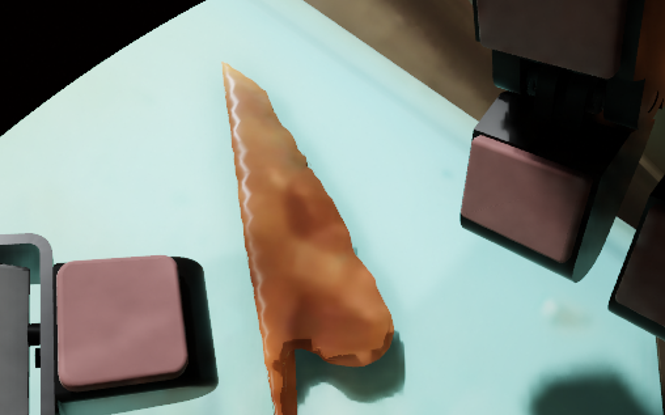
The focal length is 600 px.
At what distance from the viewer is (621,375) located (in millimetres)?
174

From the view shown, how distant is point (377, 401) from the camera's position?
163mm

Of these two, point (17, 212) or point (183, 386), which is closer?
point (183, 386)

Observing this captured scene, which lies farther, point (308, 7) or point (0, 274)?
point (308, 7)

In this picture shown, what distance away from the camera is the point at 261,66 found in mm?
194

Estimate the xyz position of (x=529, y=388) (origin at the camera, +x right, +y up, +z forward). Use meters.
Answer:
(0.054, -0.050, 0.169)

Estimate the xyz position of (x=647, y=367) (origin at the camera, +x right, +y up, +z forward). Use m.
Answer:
(0.089, -0.045, 0.176)

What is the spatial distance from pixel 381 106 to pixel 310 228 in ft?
0.179

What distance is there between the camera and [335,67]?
198 mm

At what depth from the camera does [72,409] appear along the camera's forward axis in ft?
0.322

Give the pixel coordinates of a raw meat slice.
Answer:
(334, 305)

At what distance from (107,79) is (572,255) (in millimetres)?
143

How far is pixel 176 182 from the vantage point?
17.6cm

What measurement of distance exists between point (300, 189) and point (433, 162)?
48 millimetres

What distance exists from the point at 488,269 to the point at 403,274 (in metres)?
0.026

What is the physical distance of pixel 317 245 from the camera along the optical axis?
15.9cm

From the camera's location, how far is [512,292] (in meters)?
0.179

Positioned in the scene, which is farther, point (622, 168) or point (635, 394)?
point (635, 394)
